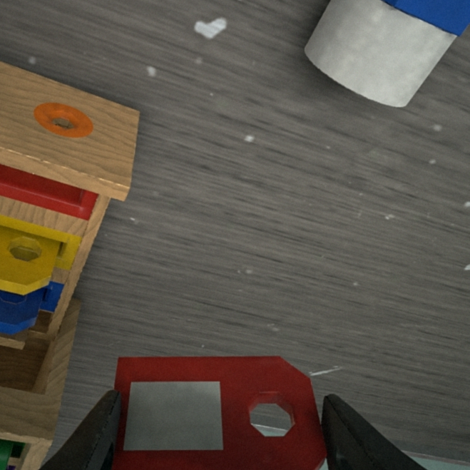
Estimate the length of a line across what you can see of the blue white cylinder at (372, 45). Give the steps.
Physical size ≈ 3.8 cm
Opposite edges: (321, 18), (427, 75)
Size in the image = √((427 - 321)² + (75 - 18)²) = 120 px
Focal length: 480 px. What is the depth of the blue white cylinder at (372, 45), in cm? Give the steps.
Depth = focal length × physical size / size in the image = 480 × 3.8 / 120 = 15.2 cm
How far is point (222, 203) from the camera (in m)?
0.227
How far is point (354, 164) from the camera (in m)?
0.215
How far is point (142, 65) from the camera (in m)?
0.183
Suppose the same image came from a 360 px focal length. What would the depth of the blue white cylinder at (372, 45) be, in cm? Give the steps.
Depth = focal length × physical size / size in the image = 360 × 3.8 / 120 = 11.4 cm
